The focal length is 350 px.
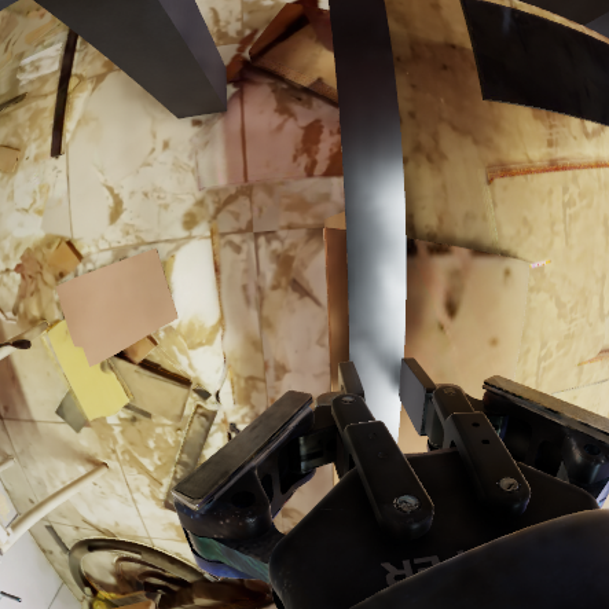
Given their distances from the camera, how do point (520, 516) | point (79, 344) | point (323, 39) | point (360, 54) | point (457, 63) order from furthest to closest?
1. point (79, 344)
2. point (323, 39)
3. point (457, 63)
4. point (360, 54)
5. point (520, 516)

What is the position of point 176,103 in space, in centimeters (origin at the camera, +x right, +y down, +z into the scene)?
(-24.4, -39.4, 58.3)

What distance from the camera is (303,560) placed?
5.7 centimetres

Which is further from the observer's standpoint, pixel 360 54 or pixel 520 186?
pixel 520 186

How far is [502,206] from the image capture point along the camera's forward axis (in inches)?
6.70

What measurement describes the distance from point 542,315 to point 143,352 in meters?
0.759

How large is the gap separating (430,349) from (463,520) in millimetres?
118

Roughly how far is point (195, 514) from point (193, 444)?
2.752 ft

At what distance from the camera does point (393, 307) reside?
0.156 meters

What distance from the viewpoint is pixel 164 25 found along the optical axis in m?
0.312

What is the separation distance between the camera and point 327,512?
0.070m

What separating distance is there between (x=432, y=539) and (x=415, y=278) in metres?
0.127

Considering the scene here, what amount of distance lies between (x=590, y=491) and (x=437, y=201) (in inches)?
5.80

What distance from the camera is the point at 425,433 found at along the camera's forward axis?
0.429 ft

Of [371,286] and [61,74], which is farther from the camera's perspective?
[61,74]

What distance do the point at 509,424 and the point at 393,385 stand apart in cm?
6.4

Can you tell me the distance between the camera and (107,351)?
695mm

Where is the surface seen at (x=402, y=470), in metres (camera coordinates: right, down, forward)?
(0.023, 0.038, 0.074)

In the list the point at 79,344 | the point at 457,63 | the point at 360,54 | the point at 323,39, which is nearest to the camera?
the point at 360,54

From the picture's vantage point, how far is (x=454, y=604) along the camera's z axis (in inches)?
1.05

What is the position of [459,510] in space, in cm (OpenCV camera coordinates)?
(3.6, 4.6, 6.6)

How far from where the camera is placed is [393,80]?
0.132 m

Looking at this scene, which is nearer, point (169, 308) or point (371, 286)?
point (371, 286)
